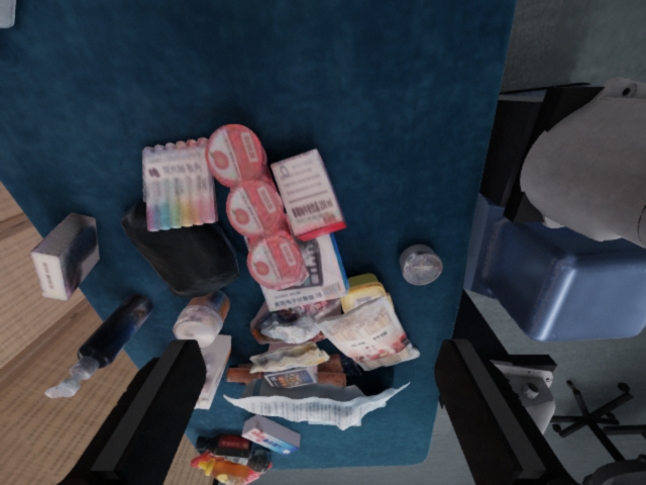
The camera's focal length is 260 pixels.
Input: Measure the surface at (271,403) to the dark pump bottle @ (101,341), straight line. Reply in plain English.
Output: The surface at (271,403) and the dark pump bottle @ (101,341) are 30.6 cm apart.
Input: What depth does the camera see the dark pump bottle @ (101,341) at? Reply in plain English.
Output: From the viewpoint of this photo, the dark pump bottle @ (101,341) is 40.5 cm away.
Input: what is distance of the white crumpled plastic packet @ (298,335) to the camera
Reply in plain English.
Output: The photo places the white crumpled plastic packet @ (298,335) at a depth of 45.2 cm.
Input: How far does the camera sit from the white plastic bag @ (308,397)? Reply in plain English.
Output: The distance from the camera to the white plastic bag @ (308,397) comes out to 51.3 cm.
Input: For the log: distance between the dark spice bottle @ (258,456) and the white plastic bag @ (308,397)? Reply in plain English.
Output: The vector from the dark spice bottle @ (258,456) to the white plastic bag @ (308,397) has a length of 44.9 cm.
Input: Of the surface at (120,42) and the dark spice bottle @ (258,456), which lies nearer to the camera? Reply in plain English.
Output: Of the surface at (120,42) and the dark spice bottle @ (258,456), the camera is closer to the surface at (120,42).
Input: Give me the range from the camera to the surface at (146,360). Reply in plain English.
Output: The distance between the lens and the surface at (146,360) is 59.5 cm.
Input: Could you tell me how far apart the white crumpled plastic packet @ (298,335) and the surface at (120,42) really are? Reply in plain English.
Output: distance from the white crumpled plastic packet @ (298,335) to the surface at (120,42) is roughly 46.1 cm
